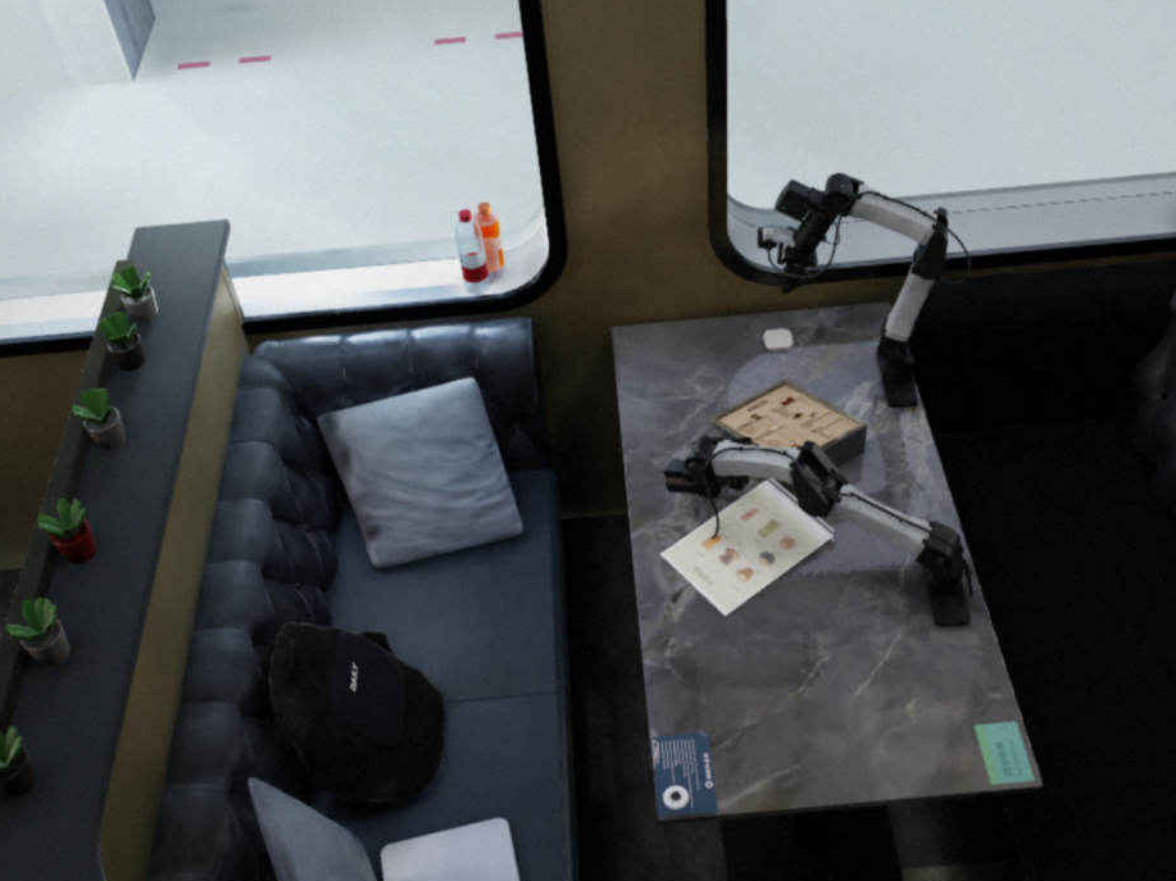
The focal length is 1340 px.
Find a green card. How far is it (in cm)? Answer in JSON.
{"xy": [1004, 763], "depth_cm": 245.9}
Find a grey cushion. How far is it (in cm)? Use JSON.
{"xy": [398, 482], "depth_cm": 320.2}
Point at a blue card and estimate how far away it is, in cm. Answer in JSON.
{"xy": [681, 768], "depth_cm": 249.5}
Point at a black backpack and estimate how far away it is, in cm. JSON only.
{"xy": [332, 695], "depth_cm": 269.4}
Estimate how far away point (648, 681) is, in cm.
263.1
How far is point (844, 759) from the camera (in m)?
2.486
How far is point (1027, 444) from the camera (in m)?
3.397
